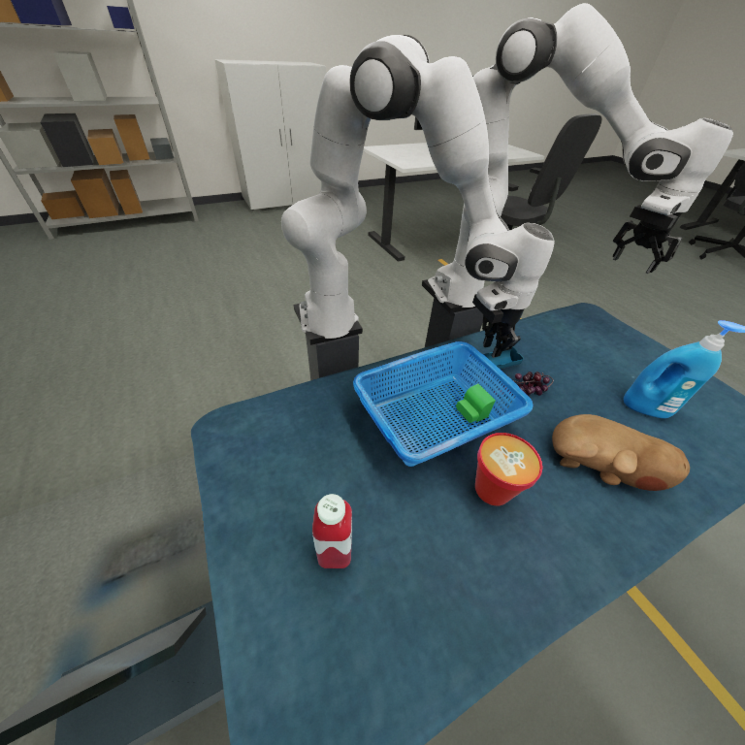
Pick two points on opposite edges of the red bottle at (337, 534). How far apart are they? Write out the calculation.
True size: about 6.0 cm
Opposite edges: (312, 534), (352, 534)
Apparent size = 352 - 312 = 40 px
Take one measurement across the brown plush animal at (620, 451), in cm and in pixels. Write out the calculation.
True size: about 13.4 cm
Opposite edges: (608, 483), (630, 427)
Apparent size = sqrt((630 - 608)^2 + (483 - 427)^2) = 60 px
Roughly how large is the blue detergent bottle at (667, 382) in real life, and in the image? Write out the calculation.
True size: about 21.3 cm
Opposite edges: (638, 412), (703, 347)
Apparent size = sqrt((703 - 638)^2 + (412 - 347)^2) = 92 px
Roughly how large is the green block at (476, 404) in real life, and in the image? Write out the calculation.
True size: about 8.3 cm
Opposite edges: (464, 417), (488, 393)
Apparent size = sqrt((488 - 464)^2 + (417 - 393)^2) = 34 px
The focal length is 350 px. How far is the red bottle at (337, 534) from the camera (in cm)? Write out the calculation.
Depth = focal length * true size / apparent size = 350 * 6.0 / 40 = 52.5 cm
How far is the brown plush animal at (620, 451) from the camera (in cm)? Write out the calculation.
Depth = focal length * true size / apparent size = 350 * 13.4 / 60 = 78.2 cm
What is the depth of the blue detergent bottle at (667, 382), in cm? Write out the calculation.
Depth = focal length * true size / apparent size = 350 * 21.3 / 92 = 81.0 cm
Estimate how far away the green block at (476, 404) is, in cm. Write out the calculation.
Depth = focal length * true size / apparent size = 350 * 8.3 / 34 = 85.4 cm
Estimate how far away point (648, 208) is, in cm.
84.4
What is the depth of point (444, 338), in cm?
131.6
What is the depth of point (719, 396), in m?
0.975
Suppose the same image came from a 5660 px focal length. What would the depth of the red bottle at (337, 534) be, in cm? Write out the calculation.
Depth = focal length * true size / apparent size = 5660 * 6.0 / 40 = 849.0 cm
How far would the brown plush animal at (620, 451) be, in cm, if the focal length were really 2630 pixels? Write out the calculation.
Depth = focal length * true size / apparent size = 2630 * 13.4 / 60 = 587.4 cm
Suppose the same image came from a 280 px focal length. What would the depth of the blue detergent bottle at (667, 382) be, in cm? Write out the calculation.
Depth = focal length * true size / apparent size = 280 * 21.3 / 92 = 64.8 cm
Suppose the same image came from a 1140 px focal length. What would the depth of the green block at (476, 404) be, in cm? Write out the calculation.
Depth = focal length * true size / apparent size = 1140 * 8.3 / 34 = 278.3 cm
